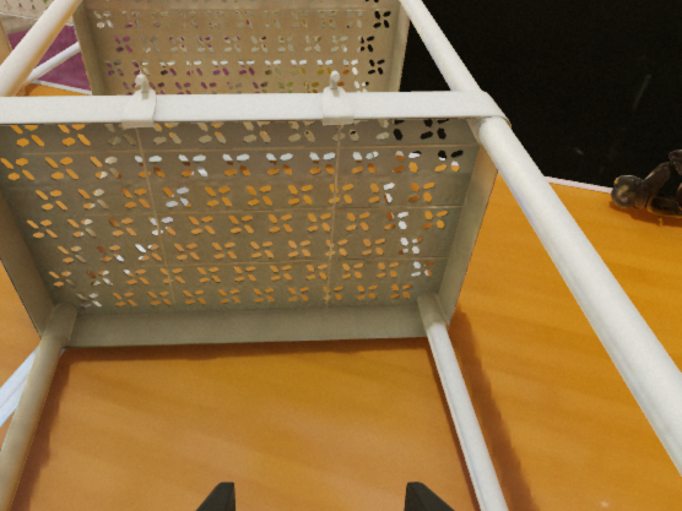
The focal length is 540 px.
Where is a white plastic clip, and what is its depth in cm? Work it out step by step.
Position in the image: (339, 103)
Edge pixels: (334, 71), (338, 124)
Span in the image = √((338 − 334)² + (124 − 71)²) = 53 px
Real span ≈ 3.1 cm
Depth = focal length × real span ÷ span in the image = 540 × 3.1 ÷ 53 = 31.6 cm
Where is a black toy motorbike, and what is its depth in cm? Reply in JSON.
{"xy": [636, 190], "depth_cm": 54.3}
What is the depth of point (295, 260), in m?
0.407
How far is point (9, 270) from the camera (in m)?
0.361
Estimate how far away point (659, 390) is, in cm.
17.3
